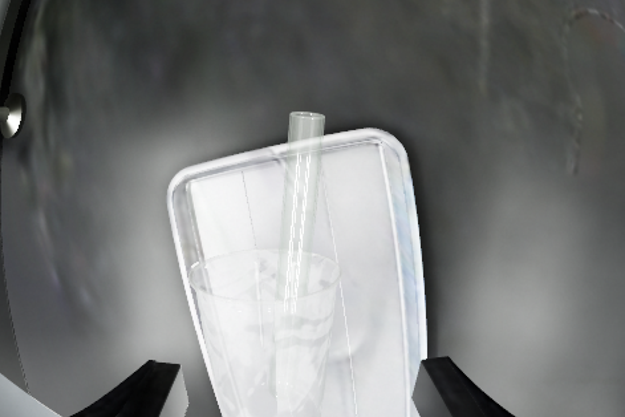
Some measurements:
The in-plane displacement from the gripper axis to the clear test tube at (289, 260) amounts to 0.3 centimetres left and 2.1 centimetres up.
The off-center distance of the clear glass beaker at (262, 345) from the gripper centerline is 1.6 centimetres left.
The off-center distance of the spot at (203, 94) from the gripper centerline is 6.0 centimetres left.
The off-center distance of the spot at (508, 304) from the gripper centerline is 14.1 centimetres right.
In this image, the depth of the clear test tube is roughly 17.7 centimetres.
